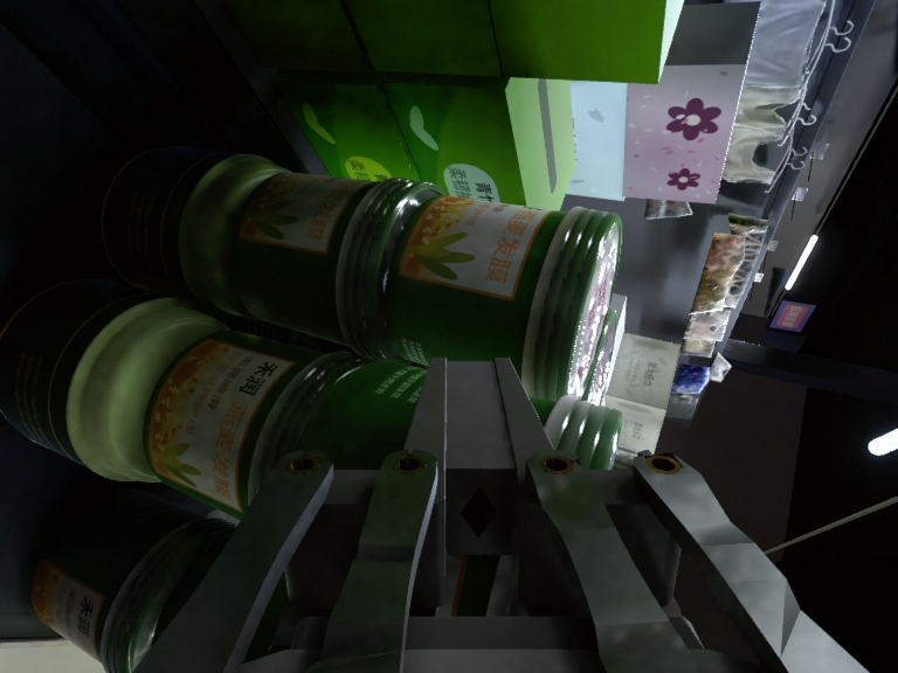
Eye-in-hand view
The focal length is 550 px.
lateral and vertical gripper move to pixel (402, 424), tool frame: left by 20 mm and down by 12 mm
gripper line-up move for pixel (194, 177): left by 141 mm and up by 52 mm
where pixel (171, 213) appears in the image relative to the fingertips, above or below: above
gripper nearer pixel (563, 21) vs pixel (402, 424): pixel (402, 424)
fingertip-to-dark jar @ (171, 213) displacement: left by 151 mm, up by 34 mm and forward by 147 mm
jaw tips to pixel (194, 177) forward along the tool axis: 158 mm
